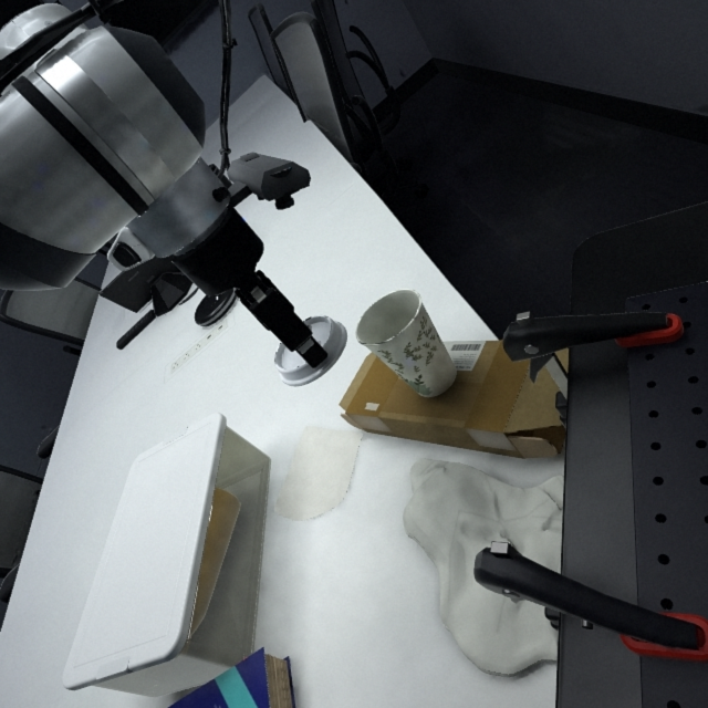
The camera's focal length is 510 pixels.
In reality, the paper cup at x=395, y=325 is 0.071 m wide.
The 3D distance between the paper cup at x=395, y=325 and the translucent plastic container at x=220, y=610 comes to 0.398 m.
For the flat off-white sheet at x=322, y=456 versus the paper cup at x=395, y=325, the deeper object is the flat off-white sheet.
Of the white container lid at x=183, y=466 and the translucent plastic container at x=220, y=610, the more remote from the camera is the white container lid.
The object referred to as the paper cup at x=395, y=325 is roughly 0.131 m long.
